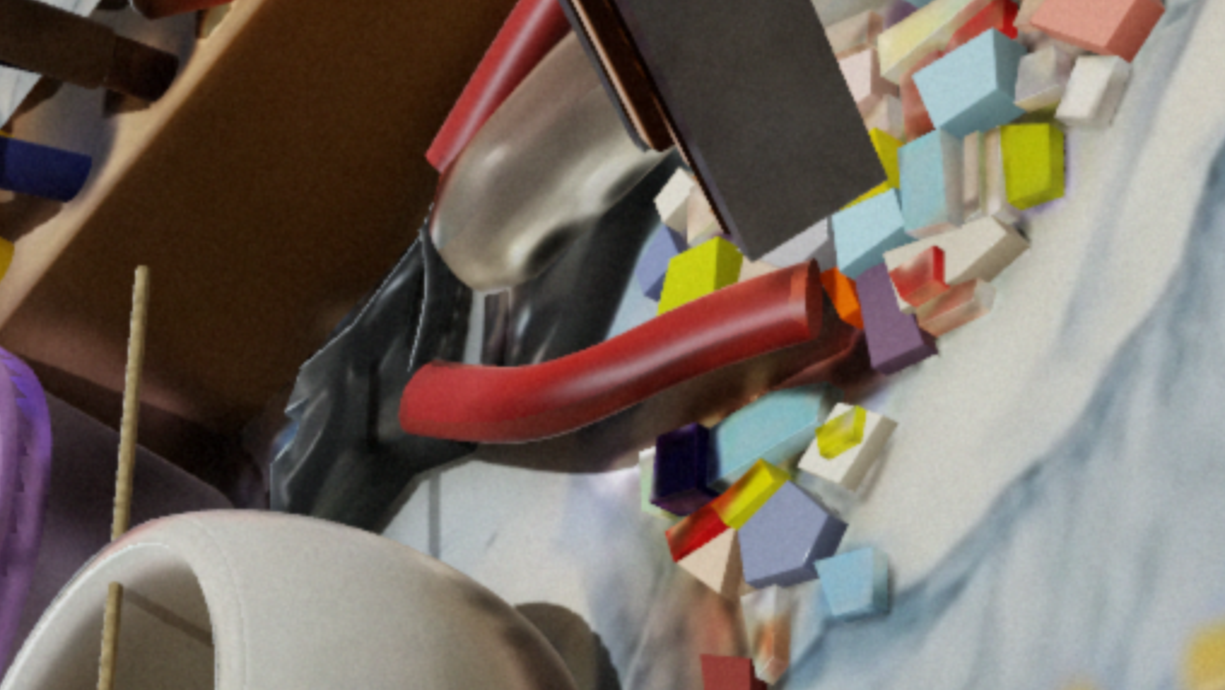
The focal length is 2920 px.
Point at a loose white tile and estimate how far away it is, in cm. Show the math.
Position in the image: (1081, 102)
Endpoints: (1079, 125), (1107, 55)
Size in the image = √((1107 - 1079)² + (125 - 55)²) = 75 px
Actual size ≈ 1.3 cm
Distance from the camera = focal length · actual size / size in the image = 2920 · 1.3 / 75 = 50.6 cm
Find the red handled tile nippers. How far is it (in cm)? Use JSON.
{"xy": [348, 394], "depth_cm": 63.0}
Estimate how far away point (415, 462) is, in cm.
61.6
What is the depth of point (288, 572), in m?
0.502
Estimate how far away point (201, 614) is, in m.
0.542
